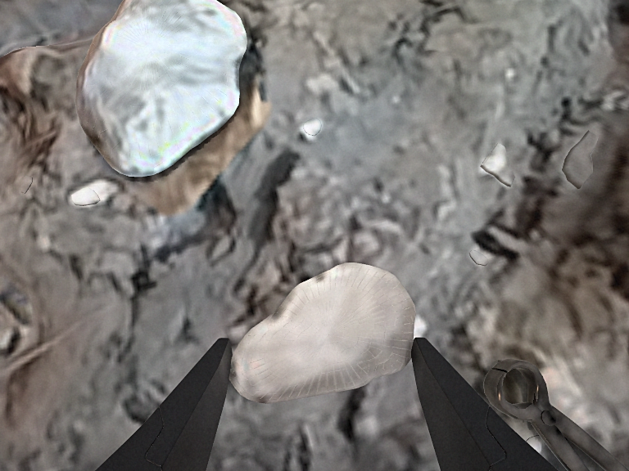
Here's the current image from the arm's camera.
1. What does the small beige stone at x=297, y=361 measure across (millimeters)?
44
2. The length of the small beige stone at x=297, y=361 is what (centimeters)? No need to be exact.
8
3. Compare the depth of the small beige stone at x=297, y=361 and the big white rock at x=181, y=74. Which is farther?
big white rock
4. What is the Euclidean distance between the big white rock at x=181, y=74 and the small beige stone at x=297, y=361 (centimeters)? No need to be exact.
18
